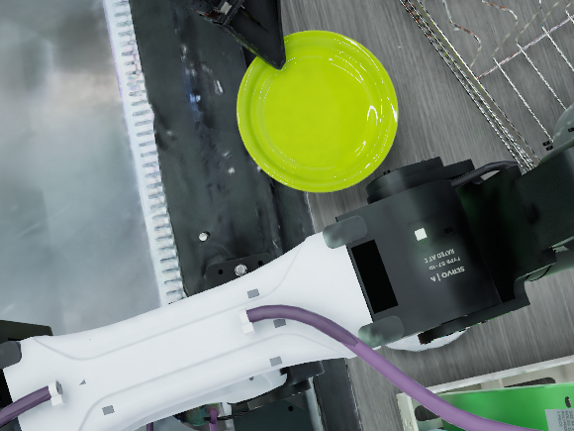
Operator: At what distance from the camera does the point at (150, 182) appear? A rough figure will do. Don't use digits.
Robot: thirty-five inches
Operator: How far apart, point to point, are the green plate seen at (306, 143) and the metal dish rack seen at (464, 72)? A rough figure will do. Don't use digits.
Robot: six inches
Operator: Note to self: check how much farther the point at (9, 13) is from the camera than the metal dish rack seen at (464, 72). A rough figure will do. Don't use digits.
Robot: five inches
Operator: Say how far the point at (383, 229) is from the point at (150, 182). A rough figure will do. Don't use digits.
Robot: twenty inches
Operator: Based on this photo, what's the distance between the point at (0, 306) and the point at (17, 258)? A rough figure will do. Don't use digits.
Robot: two inches
Operator: distance camera the green plate seen at (306, 143)
A rough figure will do. Don't use digits.
Robot: thirty-three inches
